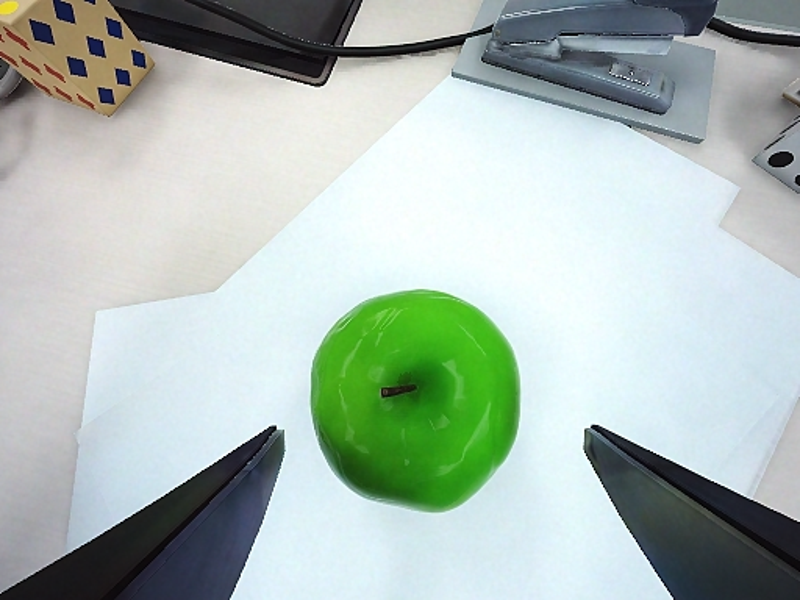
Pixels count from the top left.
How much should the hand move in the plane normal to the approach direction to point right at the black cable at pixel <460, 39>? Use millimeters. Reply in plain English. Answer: In the end effector's frame, pointing the fingers straight at the black cable at pixel <460, 39> calls for a shift of 39 mm right and 209 mm up.
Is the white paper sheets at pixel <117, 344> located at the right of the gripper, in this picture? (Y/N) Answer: N.
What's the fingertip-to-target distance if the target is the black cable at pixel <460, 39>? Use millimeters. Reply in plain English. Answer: The separation between the fingertips and the black cable at pixel <460, 39> measures 284 mm.
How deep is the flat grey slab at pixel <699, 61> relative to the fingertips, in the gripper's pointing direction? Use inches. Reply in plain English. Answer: Looking down the gripper's axis, the fingertips are behind the flat grey slab at pixel <699, 61> by 7.0 in.
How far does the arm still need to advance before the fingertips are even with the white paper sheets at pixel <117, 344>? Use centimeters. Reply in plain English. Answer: In the pointing direction, the distance still to close between the jaws and the white paper sheets at pixel <117, 344> is 8.1 cm.
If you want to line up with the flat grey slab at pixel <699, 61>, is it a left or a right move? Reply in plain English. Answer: To center on the flat grey slab at pixel <699, 61>, the arm must translate right.
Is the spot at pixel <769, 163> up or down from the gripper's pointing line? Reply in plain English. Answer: For pointing at the spot at pixel <769, 163>, the required vertical shift in gripper coordinates is up.
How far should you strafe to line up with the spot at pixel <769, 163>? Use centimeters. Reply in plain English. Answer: The TCP must translate sideways to align with the spot at pixel <769, 163>, by 23.5 cm right.
